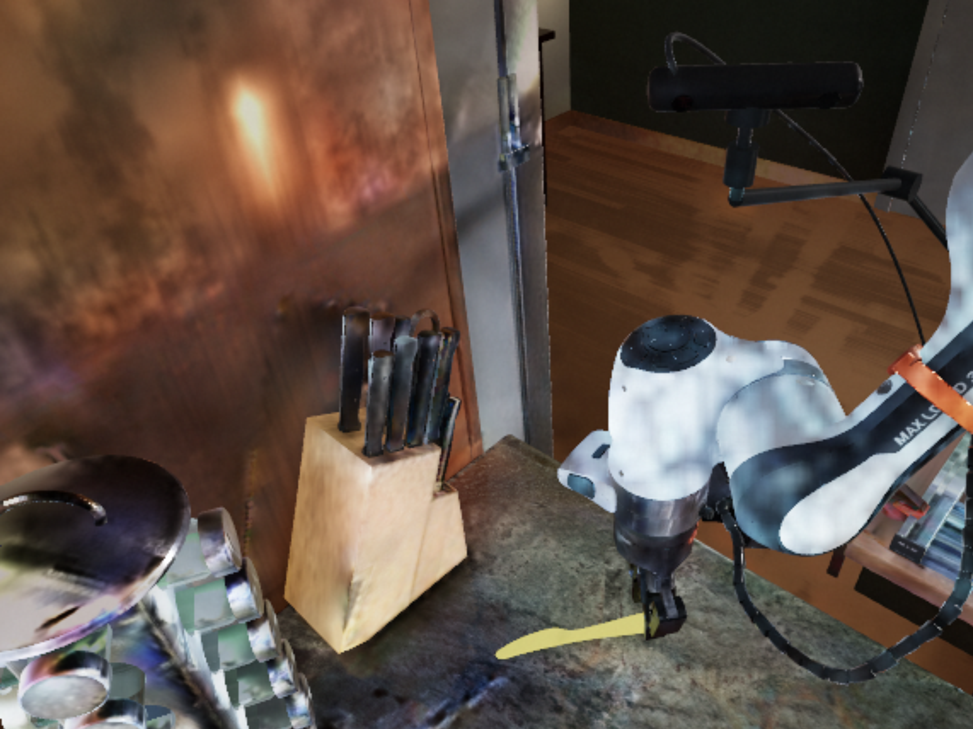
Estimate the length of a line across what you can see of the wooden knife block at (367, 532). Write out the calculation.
Physical size ≈ 18.7 cm
Edge pixels: (293, 523), (465, 544)
Apparent size = √((465 − 293)² + (544 − 523)²) = 173 px
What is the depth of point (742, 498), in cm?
52.6
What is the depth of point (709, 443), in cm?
58.9
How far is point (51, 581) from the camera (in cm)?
45.1
